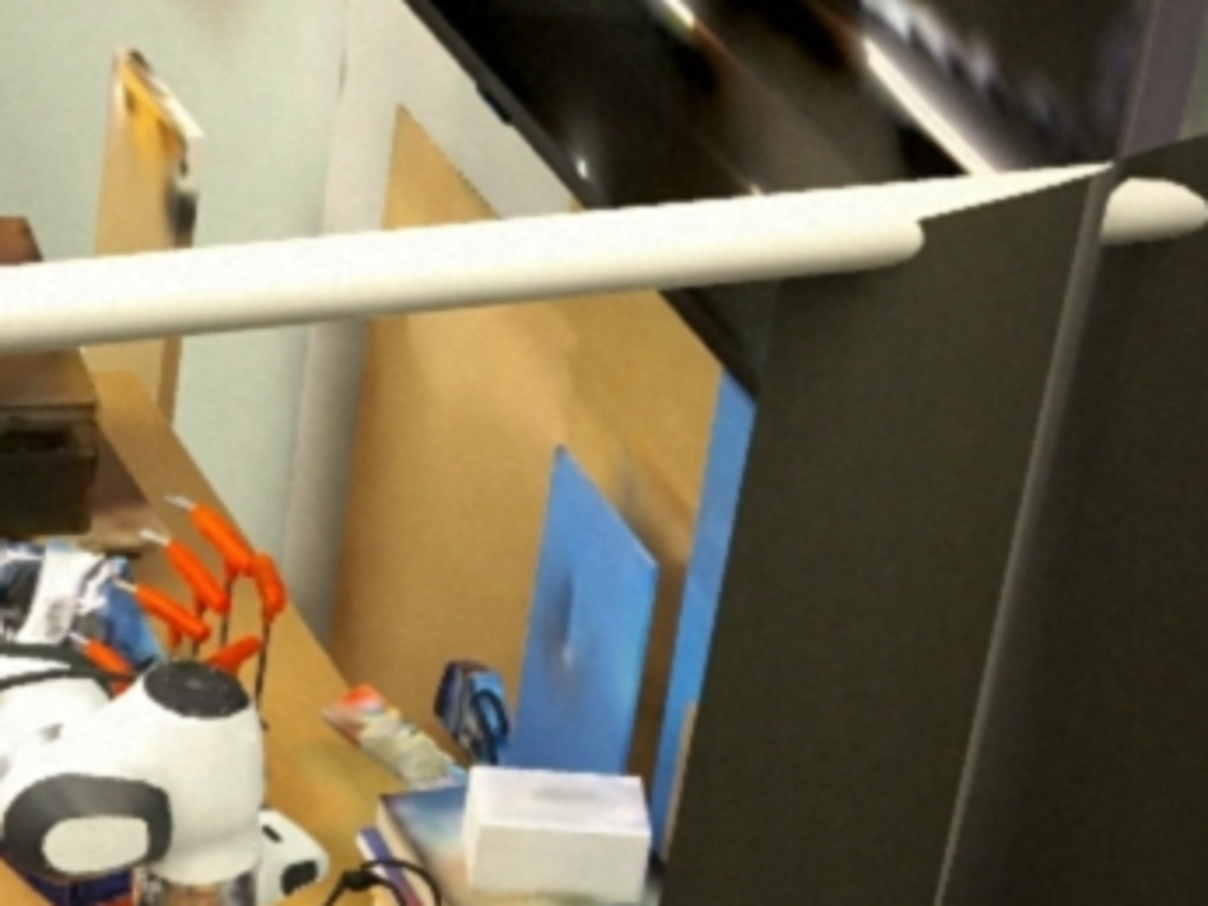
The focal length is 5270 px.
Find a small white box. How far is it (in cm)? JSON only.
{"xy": [547, 855], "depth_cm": 362.2}
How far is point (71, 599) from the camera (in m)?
4.00
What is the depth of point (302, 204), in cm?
508.0
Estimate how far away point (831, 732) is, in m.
2.25
